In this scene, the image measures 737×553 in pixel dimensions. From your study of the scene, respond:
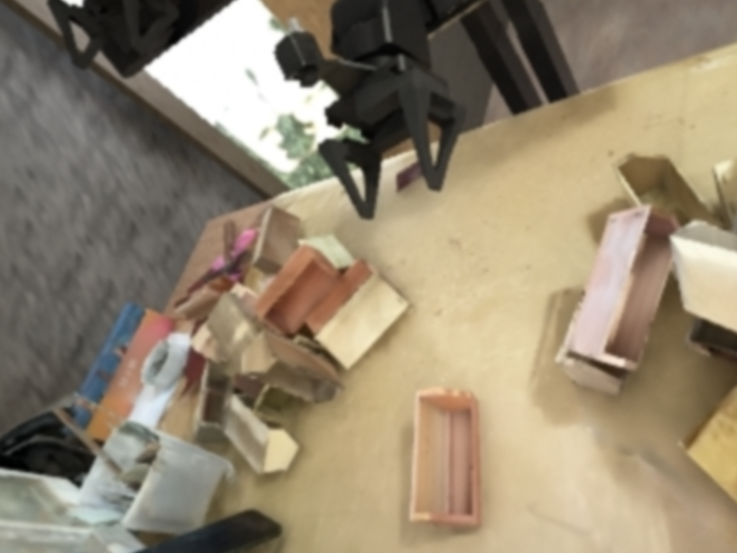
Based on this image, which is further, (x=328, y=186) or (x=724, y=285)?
(x=328, y=186)

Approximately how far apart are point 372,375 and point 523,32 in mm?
784

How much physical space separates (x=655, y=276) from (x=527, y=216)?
221mm

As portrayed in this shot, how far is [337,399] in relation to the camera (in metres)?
0.620

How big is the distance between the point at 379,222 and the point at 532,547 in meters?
0.529

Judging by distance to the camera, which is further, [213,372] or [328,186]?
[328,186]

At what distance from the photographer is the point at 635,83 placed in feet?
1.805

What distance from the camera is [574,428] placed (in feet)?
1.274

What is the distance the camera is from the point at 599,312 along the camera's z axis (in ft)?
1.114

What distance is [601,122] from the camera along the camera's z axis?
55.5 cm

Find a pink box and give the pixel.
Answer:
(608,314)

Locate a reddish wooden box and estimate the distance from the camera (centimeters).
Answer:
(451, 444), 46.3 centimeters

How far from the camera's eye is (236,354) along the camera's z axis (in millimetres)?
672

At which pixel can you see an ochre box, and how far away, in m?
[729,444], 0.271 m

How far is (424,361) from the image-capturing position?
1.806 ft

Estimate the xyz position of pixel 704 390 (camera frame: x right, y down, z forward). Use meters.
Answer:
(0.277, 0.096, 0.334)

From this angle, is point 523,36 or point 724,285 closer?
point 724,285

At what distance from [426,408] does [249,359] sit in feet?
0.788

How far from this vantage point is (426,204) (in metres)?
0.706

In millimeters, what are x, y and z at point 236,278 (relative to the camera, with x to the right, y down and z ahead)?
(-269, 16, 1012)

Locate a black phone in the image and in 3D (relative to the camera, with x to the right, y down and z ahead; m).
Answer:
(202, 542), at (-0.188, 0.315, 0.530)
